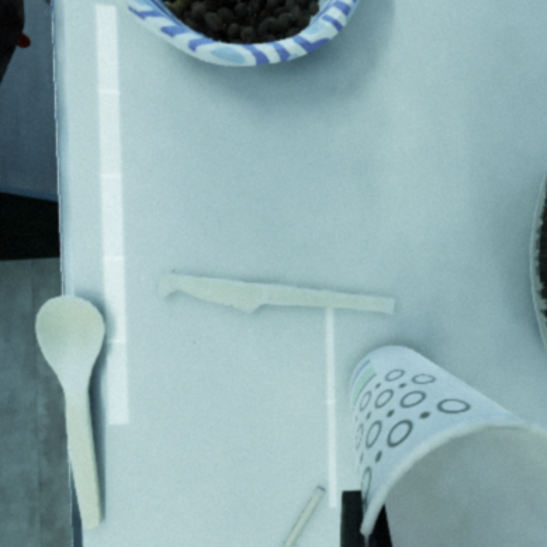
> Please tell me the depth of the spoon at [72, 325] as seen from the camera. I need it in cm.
23
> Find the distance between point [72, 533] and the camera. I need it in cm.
30
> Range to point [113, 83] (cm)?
21
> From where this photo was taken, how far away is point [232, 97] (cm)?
21
